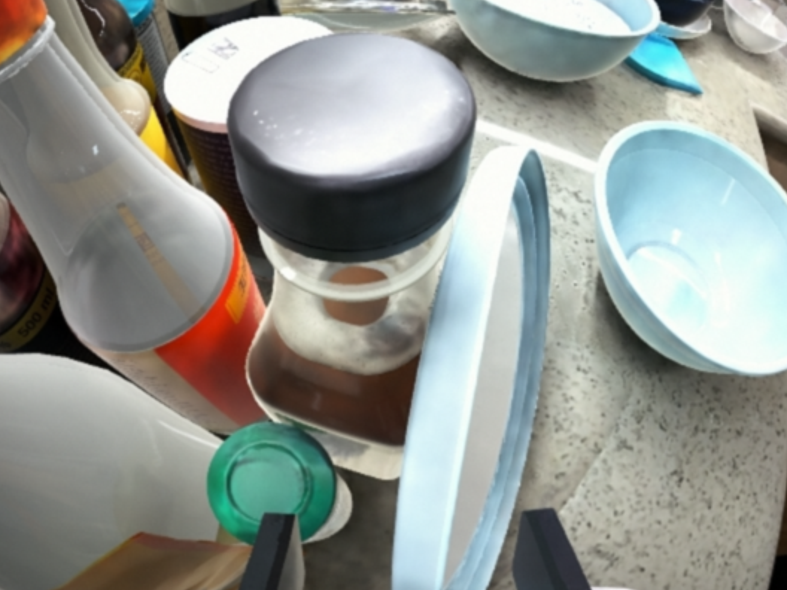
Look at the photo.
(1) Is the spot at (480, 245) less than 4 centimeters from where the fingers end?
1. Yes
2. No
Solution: 2
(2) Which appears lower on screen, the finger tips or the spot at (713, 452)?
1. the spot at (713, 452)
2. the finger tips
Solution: 2
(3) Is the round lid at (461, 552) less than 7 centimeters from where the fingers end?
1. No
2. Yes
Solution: 1
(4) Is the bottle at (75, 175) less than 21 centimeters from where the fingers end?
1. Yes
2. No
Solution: 1
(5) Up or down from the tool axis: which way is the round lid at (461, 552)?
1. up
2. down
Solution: 2
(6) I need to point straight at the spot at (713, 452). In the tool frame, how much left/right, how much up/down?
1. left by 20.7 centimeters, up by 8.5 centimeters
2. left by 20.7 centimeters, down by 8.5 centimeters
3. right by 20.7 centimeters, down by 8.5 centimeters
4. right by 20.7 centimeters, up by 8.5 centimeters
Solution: 3
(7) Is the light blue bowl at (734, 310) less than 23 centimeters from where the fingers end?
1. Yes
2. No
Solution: 2
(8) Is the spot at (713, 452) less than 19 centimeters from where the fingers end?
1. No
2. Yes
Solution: 1
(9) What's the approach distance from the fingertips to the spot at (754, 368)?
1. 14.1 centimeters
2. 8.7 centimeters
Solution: 2
